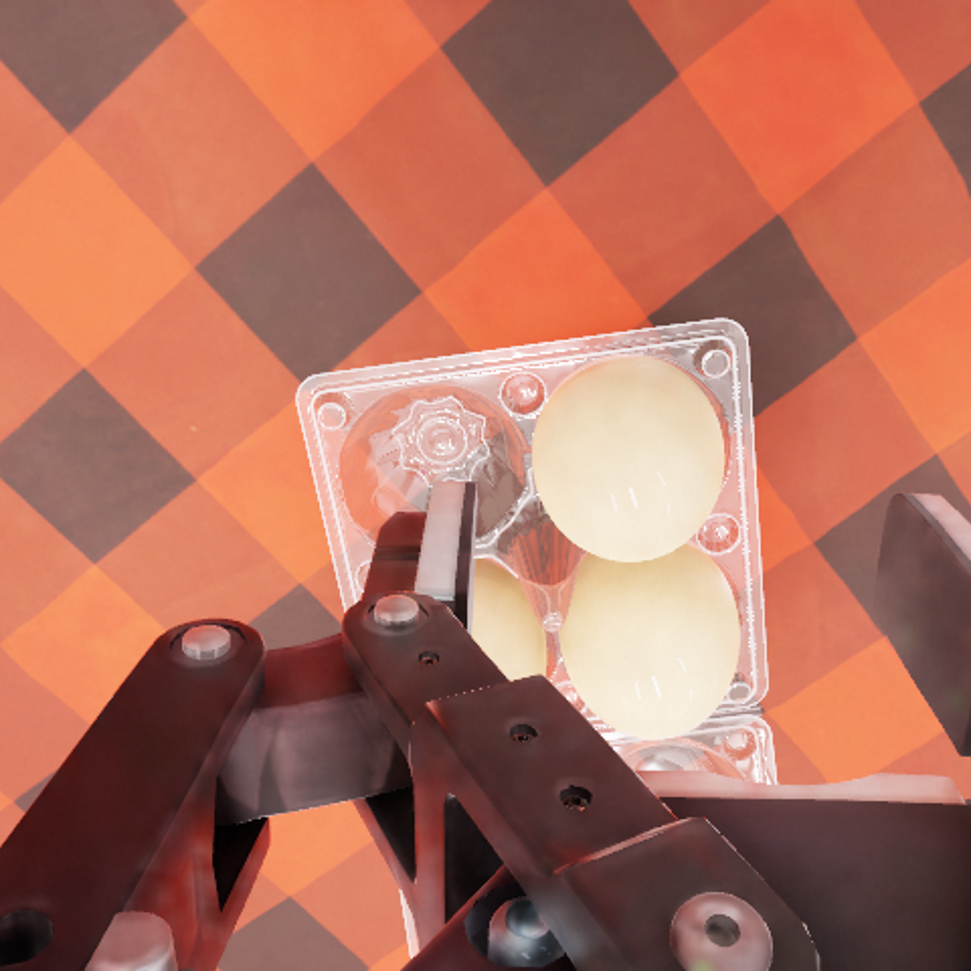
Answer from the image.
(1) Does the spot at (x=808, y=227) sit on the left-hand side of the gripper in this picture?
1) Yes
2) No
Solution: 2
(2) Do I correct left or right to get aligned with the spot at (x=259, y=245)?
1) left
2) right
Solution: 1
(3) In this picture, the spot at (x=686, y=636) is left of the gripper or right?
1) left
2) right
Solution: 2
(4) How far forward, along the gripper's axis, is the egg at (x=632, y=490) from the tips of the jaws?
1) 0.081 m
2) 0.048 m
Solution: 2
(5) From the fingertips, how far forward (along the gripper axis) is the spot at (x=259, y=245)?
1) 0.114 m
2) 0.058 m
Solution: 1
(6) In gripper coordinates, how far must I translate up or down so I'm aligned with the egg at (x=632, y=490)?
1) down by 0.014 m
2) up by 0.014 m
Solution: 1
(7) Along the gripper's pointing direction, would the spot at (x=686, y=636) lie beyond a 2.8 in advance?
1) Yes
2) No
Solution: 2
